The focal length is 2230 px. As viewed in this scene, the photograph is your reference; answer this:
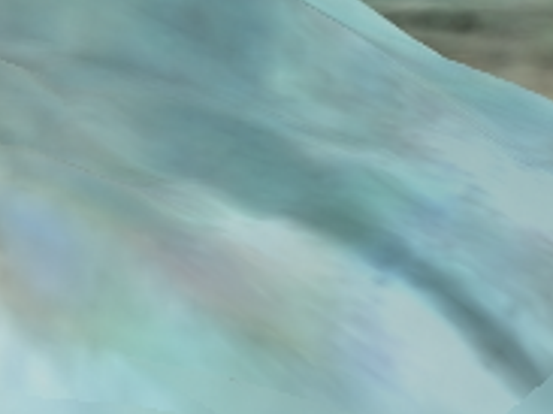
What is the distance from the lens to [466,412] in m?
0.27

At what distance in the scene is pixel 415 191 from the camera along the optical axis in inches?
11.81

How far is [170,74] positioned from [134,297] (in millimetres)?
71

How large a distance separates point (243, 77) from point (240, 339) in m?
0.07

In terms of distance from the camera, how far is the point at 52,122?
0.955 feet

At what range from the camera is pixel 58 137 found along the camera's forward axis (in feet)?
0.94

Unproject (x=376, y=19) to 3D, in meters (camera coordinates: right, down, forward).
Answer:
(0.017, -0.032, 0.378)

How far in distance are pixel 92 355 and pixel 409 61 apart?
0.11 m

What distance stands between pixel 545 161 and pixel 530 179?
14mm

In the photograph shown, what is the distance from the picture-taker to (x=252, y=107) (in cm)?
31.2

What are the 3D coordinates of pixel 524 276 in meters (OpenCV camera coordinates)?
(0.032, 0.009, 0.289)

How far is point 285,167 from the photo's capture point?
294 millimetres

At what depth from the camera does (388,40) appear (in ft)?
1.18

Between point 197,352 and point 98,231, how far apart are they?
0.02 meters

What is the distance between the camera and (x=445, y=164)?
31.0 centimetres

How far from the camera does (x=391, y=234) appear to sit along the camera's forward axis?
0.29m

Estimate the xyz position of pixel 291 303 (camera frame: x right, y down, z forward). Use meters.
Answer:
(0.002, 0.012, 0.266)

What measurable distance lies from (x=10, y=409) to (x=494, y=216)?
3.21 inches
